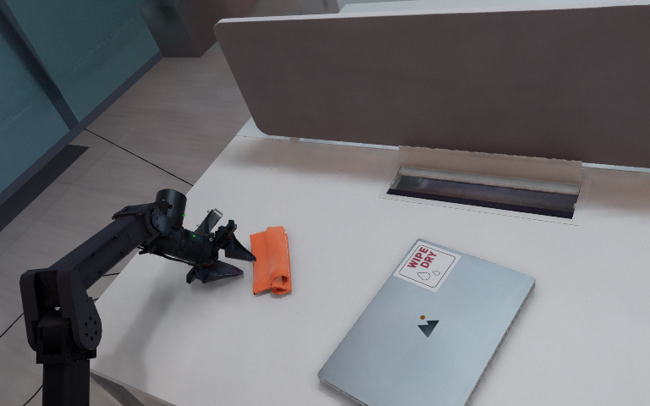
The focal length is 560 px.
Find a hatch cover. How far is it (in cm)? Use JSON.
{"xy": [544, 175], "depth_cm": 109.0}
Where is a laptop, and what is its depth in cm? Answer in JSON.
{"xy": [418, 334], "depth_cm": 90.7}
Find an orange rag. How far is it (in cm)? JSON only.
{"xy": [275, 261], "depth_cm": 109.8}
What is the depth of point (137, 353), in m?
1.078
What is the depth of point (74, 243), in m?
2.678
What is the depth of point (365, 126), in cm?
127.3
